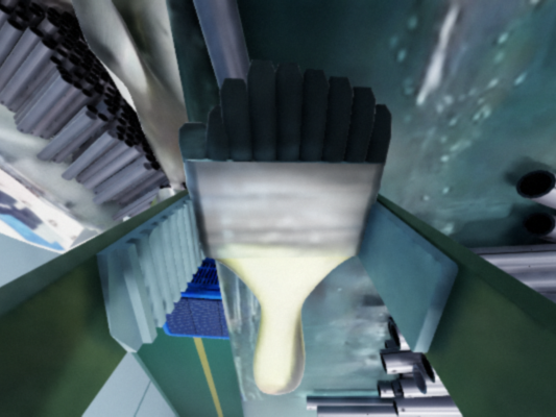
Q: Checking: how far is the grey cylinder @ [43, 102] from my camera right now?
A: It's 33.7 cm away.
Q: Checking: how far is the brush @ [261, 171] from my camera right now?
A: It's 6.1 cm away.
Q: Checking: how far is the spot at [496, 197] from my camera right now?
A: It's 12.8 cm away.
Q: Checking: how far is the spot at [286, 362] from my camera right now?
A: It's 11.5 cm away.
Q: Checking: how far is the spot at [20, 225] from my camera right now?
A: It's 44.8 cm away.
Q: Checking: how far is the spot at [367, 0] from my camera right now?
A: It's 8.4 cm away.
